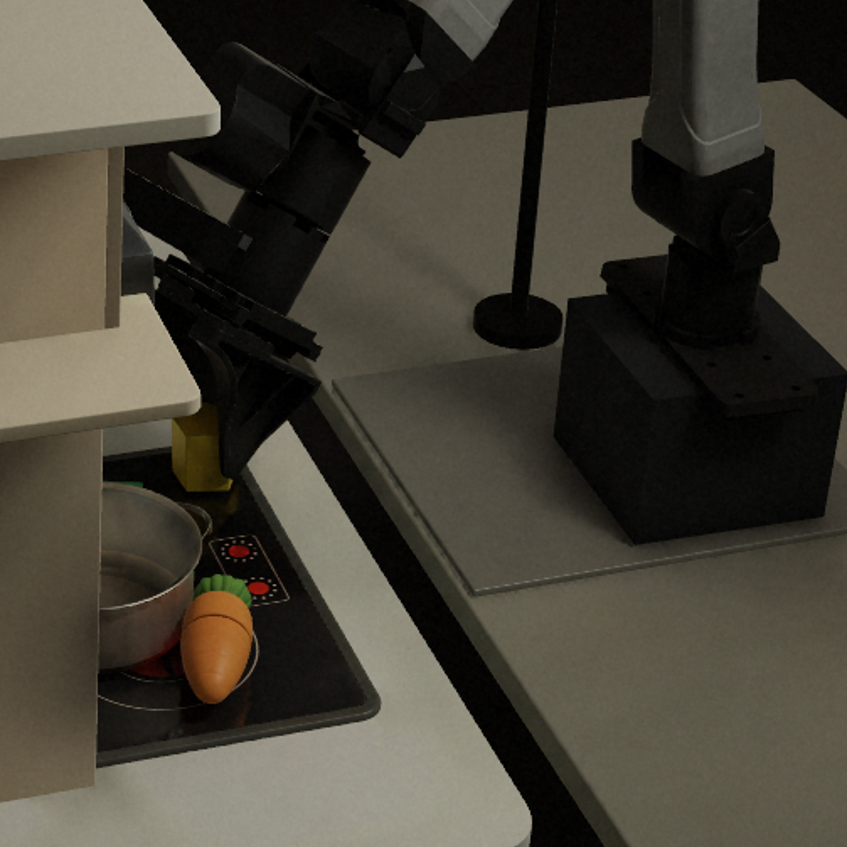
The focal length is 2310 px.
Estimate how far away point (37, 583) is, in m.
1.096
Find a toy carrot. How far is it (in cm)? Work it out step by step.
Pixel: (221, 639)
Opposite edges: (215, 616), (215, 703)
Apparent size = 703 - 616 = 87 px
Real size ≈ 4.8 cm
Depth = focal length * real size / apparent size = 2310 * 4.8 / 87 = 127.4 cm
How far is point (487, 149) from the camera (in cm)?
211.5
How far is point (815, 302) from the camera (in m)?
1.864
